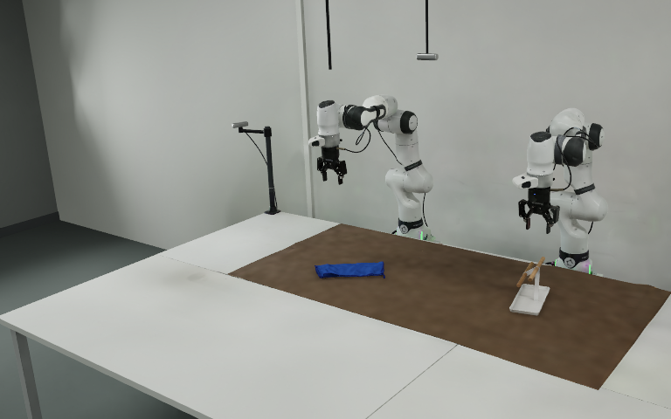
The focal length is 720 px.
> Estimate the distance between the camera and the blue towel at pixel (326, 271). (in meters)
roughly 3.02 metres
> How distant is the surface at (248, 240) from the blue towel at pixel (326, 271) (meters)?
roughly 0.63 metres
> Taking depth into account, what's the distance between the white stand at pixel (530, 300) and the surface at (318, 273) (meters)?
roughly 0.86 metres
> Which is the closer of the two, the surface at (182, 413) or the white stand at pixel (530, 300)?
the white stand at pixel (530, 300)
> In this picture, how far from the camera is the surface at (88, 332) (meters)?
roughly 2.62 metres
> Is the surface at (646, 70) or the surface at (348, 8) the nearer one?
the surface at (646, 70)
> Is the surface at (258, 300) more remote from the camera than the surface at (248, 240)? (Y/N)
N
